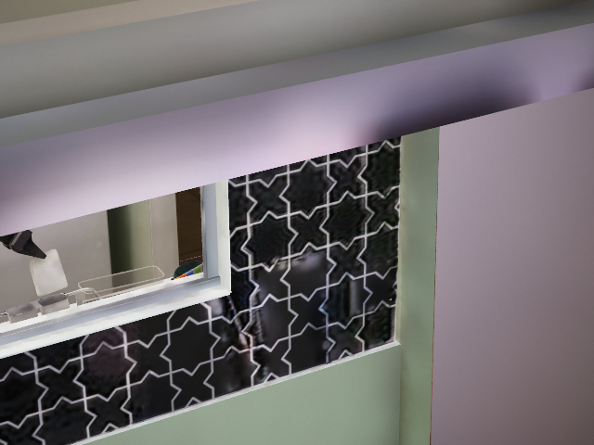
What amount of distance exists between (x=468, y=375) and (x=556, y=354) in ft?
0.946

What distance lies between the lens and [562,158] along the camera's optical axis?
368.6cm

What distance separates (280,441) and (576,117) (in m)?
1.081

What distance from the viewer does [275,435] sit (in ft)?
12.147

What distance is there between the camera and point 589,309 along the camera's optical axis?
3.933m

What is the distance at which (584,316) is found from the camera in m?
3.932

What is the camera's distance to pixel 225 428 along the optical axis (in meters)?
3.612

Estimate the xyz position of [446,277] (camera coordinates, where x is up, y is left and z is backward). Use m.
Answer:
(-0.134, -0.362, -3.627)

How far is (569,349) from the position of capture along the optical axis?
394.9 centimetres

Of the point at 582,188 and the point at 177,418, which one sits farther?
the point at 582,188

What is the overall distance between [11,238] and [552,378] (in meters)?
1.450

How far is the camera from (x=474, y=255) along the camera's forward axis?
3649mm

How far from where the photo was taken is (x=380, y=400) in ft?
12.619

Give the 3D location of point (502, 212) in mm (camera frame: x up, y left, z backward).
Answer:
(24, -500, -3646)

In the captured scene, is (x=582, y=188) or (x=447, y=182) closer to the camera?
(x=447, y=182)

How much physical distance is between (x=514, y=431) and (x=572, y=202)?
64.2cm
